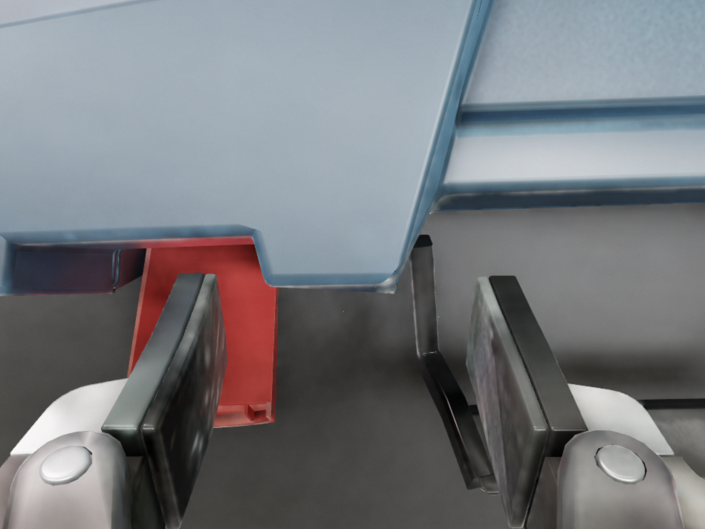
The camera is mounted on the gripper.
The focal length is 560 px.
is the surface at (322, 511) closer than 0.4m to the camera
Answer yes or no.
Yes
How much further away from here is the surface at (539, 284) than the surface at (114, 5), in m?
0.096m
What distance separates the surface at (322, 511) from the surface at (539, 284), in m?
0.107m
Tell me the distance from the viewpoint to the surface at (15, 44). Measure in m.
0.091m
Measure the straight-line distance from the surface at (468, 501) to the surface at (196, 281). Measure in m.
0.140m
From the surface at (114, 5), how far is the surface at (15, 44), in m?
0.018m
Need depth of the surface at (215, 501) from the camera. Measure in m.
0.193m
